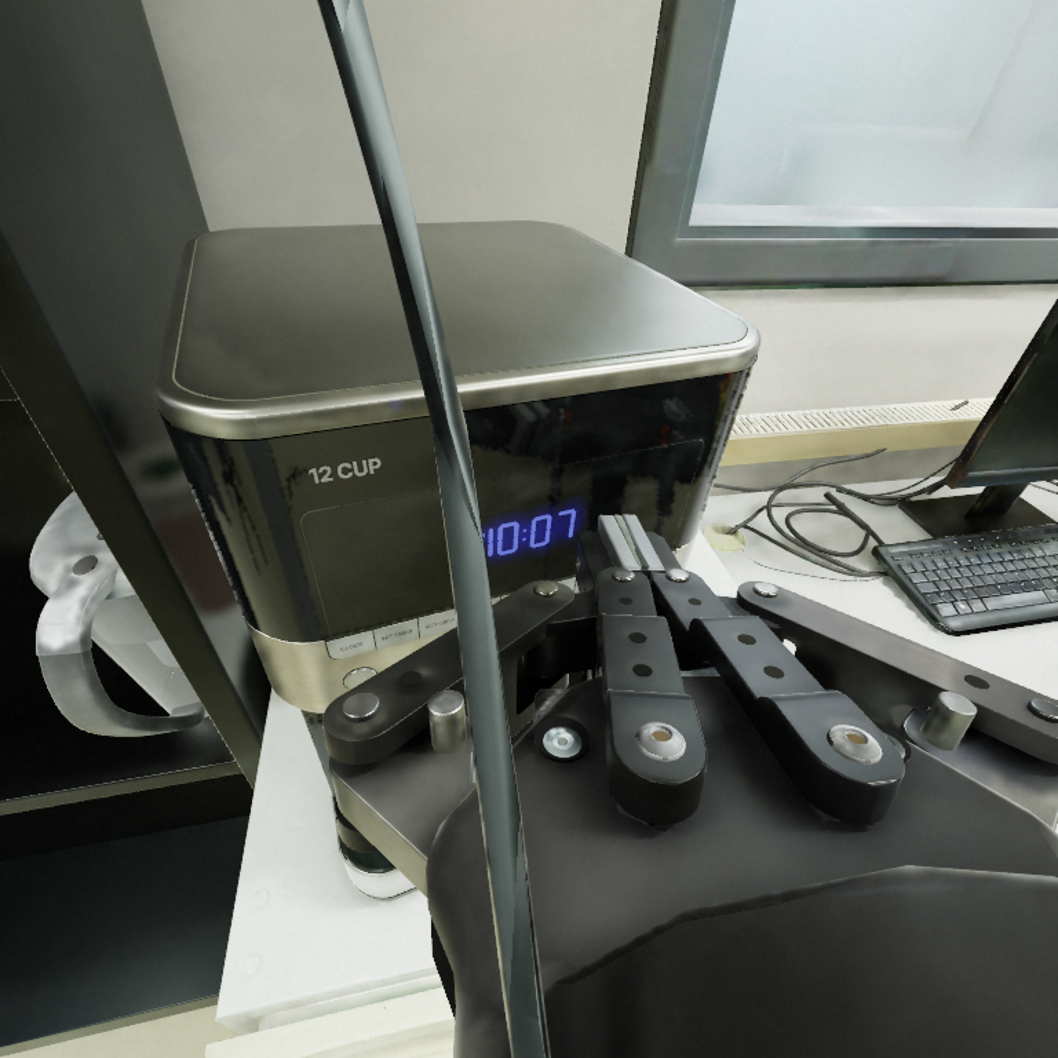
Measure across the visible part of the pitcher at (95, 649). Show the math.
Real size ≈ 14.4 cm
Edges: (58, 587), (147, 735)
Size in pixels = √((147 - 58)² + (735 - 587)²) = 173 px
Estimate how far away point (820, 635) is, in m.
0.111
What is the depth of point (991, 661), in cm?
71.7
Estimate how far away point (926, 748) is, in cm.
9.3
